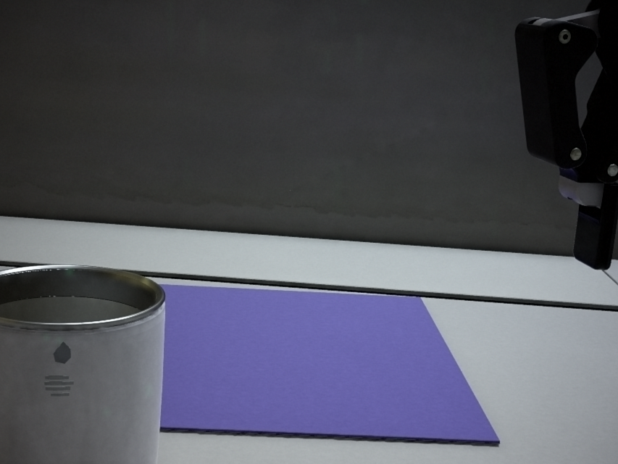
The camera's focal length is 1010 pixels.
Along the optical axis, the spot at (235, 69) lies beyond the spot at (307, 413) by 15.1 inches.
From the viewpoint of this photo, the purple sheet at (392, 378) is 24.3 inches away.
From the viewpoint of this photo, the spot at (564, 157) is 15.9 inches away.
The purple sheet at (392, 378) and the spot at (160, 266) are 11.3 inches apart.
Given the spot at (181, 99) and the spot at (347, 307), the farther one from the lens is the spot at (181, 99).
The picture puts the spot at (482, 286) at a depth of 33.3 inches.
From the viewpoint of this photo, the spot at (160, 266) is 33.0 inches away.
